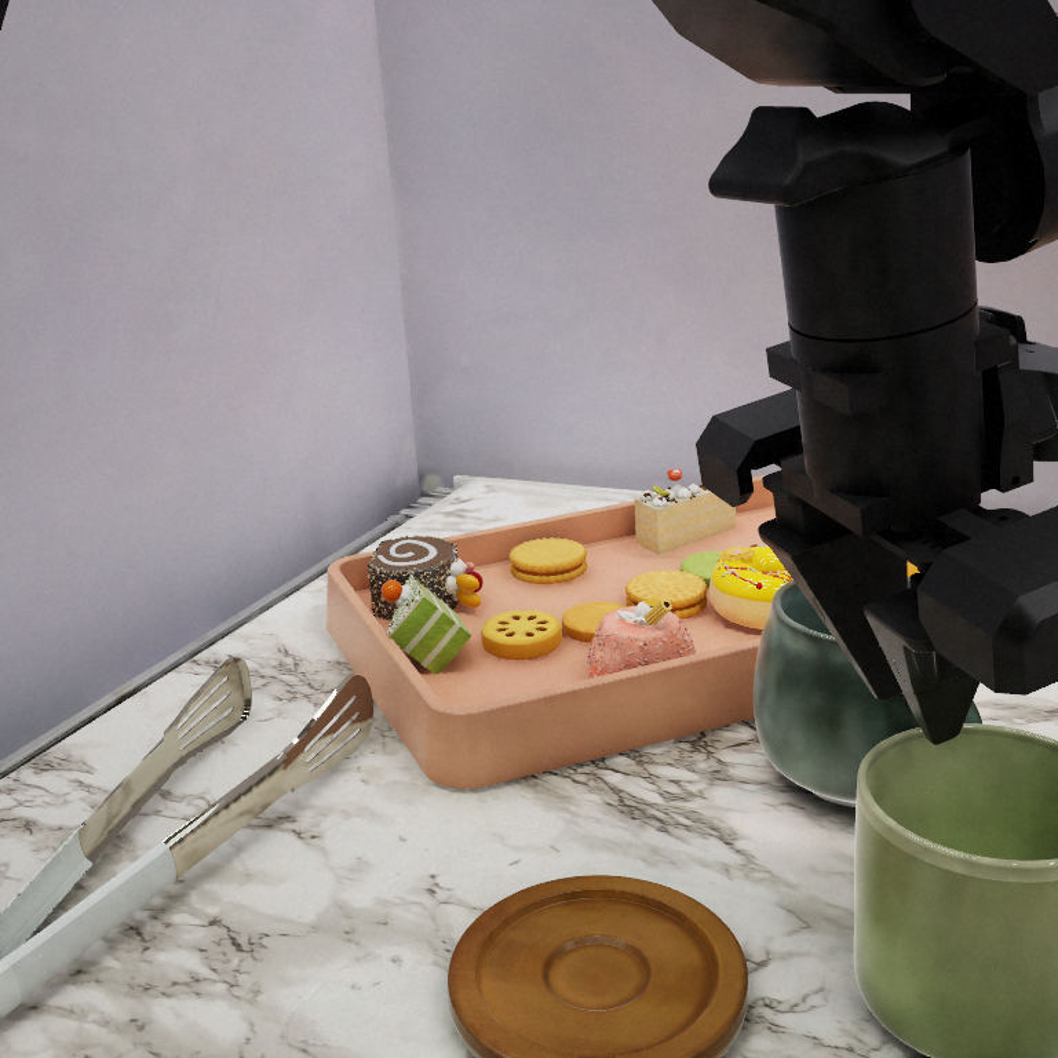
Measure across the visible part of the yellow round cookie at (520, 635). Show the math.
True size ≈ 4.5 cm
Edge pixels: (481, 635), (561, 635)
Size in the image = 561 − 481 = 80 px
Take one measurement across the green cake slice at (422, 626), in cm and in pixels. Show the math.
True size ≈ 5.6 cm
Edge pixels: (381, 591), (456, 654)
Size in the image = √((456 − 381)² + (654 − 591)²) = 98 px
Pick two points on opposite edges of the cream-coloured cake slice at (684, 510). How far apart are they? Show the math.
True size ≈ 3.9 cm
Edge pixels: (683, 487), (687, 545)
Size in the image = √((687 − 683)² + (545 − 487)²) = 58 px
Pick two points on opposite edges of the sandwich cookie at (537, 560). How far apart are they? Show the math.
True size ≈ 4.8 cm
Edge pixels: (509, 560), (585, 560)
Size in the image = 585 − 509 = 76 px
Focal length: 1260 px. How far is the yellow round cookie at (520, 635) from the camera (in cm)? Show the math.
Depth = focal length × true size / size in the image = 1260 × 4.5 / 80 = 70.9 cm
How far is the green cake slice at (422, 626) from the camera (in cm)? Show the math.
Depth = focal length × true size / size in the image = 1260 × 5.6 / 98 = 72.0 cm
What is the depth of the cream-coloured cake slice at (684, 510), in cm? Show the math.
Depth = focal length × true size / size in the image = 1260 × 3.9 / 58 = 84.7 cm
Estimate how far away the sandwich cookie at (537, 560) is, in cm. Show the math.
Depth = focal length × true size / size in the image = 1260 × 4.8 / 76 = 79.6 cm
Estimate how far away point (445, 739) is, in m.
0.602
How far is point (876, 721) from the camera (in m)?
0.538
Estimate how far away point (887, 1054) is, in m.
0.438
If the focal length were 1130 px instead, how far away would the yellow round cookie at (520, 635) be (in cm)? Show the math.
Depth = focal length × true size / size in the image = 1130 × 4.5 / 80 = 63.6 cm
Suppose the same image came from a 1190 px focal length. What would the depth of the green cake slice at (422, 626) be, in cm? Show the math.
Depth = focal length × true size / size in the image = 1190 × 5.6 / 98 = 68.0 cm
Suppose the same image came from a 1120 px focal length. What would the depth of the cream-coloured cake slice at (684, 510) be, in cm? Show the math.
Depth = focal length × true size / size in the image = 1120 × 3.9 / 58 = 75.3 cm
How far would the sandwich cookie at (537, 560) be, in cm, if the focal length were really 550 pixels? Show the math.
Depth = focal length × true size / size in the image = 550 × 4.8 / 76 = 34.7 cm
